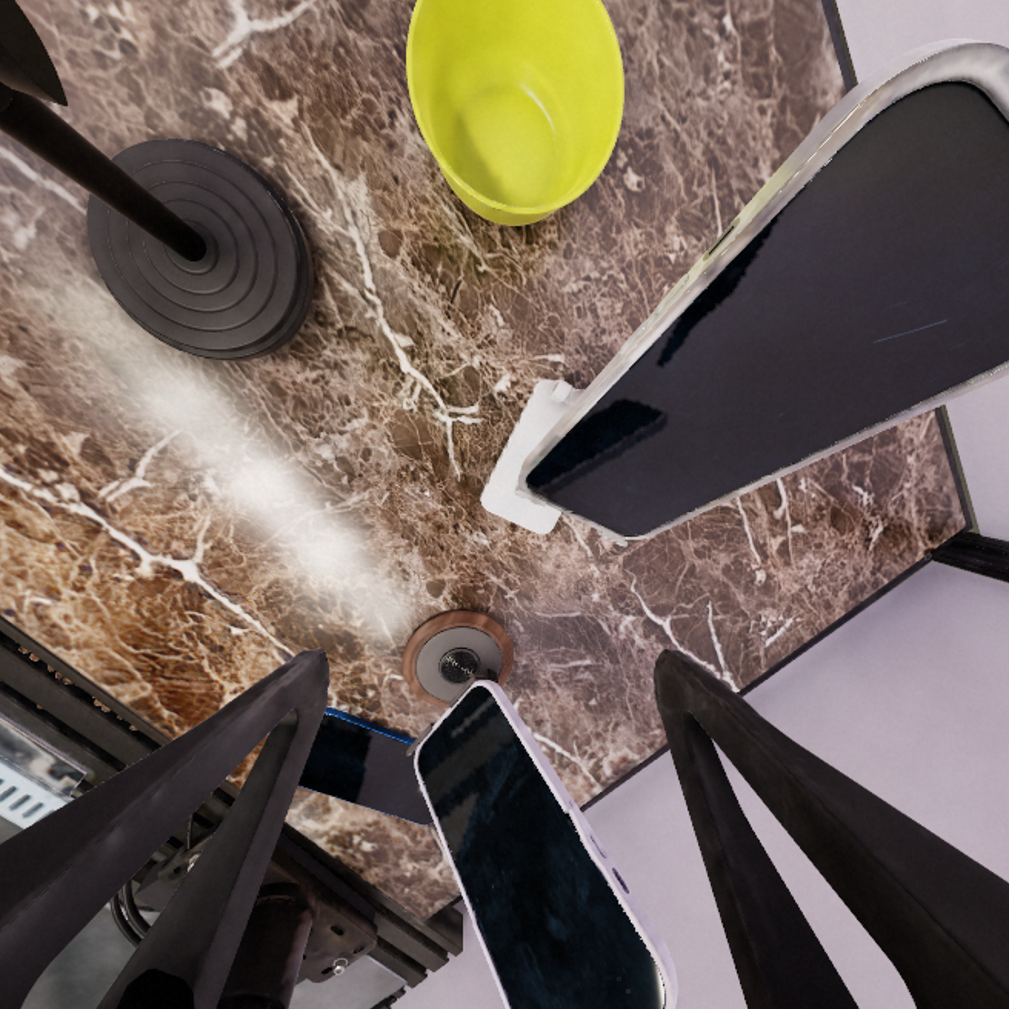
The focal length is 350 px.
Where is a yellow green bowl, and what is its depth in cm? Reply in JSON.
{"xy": [534, 76], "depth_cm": 21.1}
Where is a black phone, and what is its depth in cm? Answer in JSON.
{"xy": [520, 843], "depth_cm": 17.8}
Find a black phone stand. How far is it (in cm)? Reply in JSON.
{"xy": [180, 209], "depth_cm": 19.2}
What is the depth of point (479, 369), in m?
0.254
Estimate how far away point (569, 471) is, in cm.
15.2
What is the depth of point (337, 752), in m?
0.295
